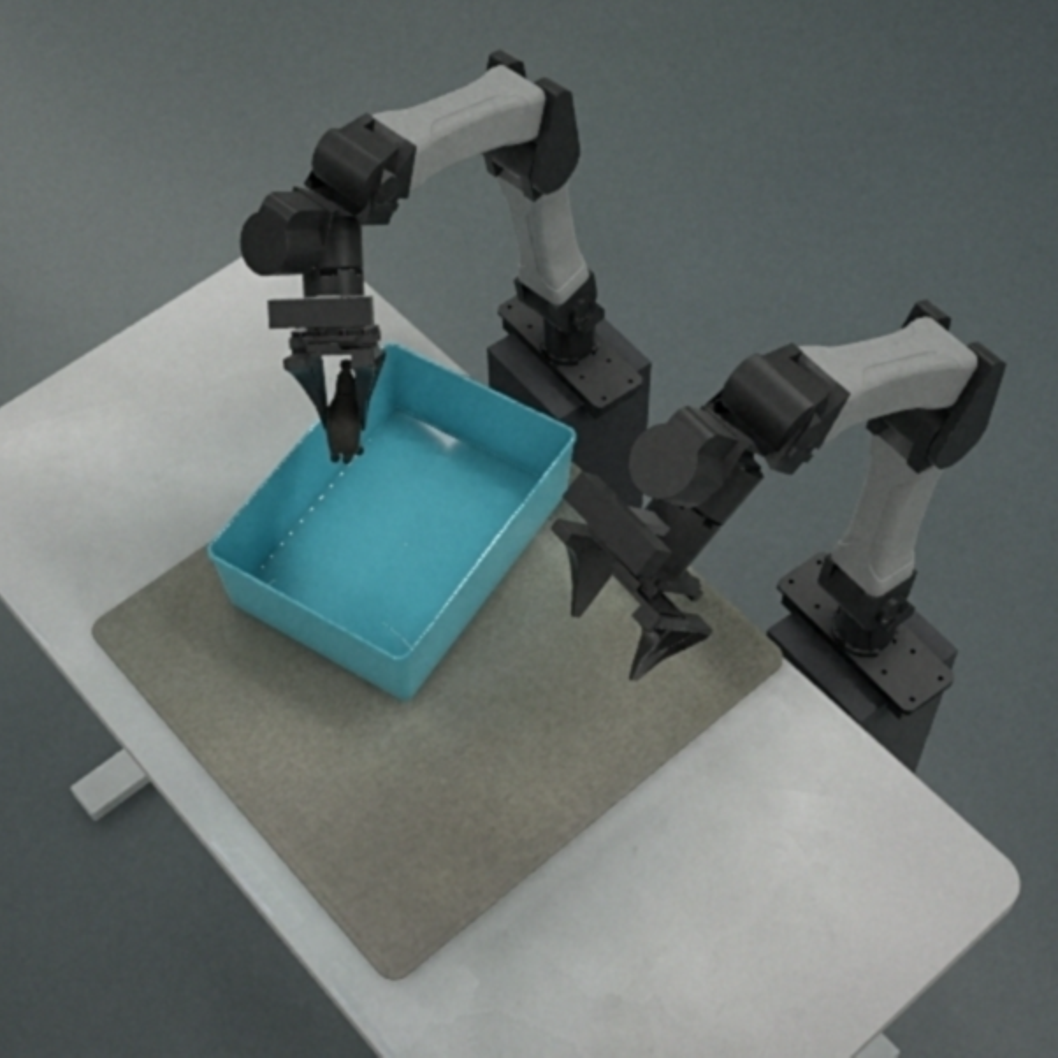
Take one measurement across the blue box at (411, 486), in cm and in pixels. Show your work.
Real size ~ 32.9 cm
Endpoints: (296, 639), (486, 388)
Size in pixels = sqrt((486 - 296)**2 + (639 - 388)**2) = 315 px
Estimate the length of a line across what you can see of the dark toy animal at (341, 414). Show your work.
Real size ~ 9.0 cm
Endpoints: (338, 374), (346, 463)
Size in pixels = sqrt((346 - 338)**2 + (463 - 374)**2) = 89 px
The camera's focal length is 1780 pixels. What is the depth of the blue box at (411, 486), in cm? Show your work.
Depth = focal length * real size / size in pixels = 1780 * 32.9 / 315 = 185.9 cm
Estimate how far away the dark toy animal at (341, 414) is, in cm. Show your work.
Depth = focal length * real size / size in pixels = 1780 * 9.0 / 89 = 180.0 cm
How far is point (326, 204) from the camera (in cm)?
158.1
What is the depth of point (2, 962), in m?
2.360
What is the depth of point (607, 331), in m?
2.148
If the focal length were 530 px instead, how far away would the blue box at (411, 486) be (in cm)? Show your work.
Depth = focal length * real size / size in pixels = 530 * 32.9 / 315 = 55.4 cm
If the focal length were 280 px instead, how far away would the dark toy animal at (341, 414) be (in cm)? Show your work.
Depth = focal length * real size / size in pixels = 280 * 9.0 / 89 = 28.3 cm
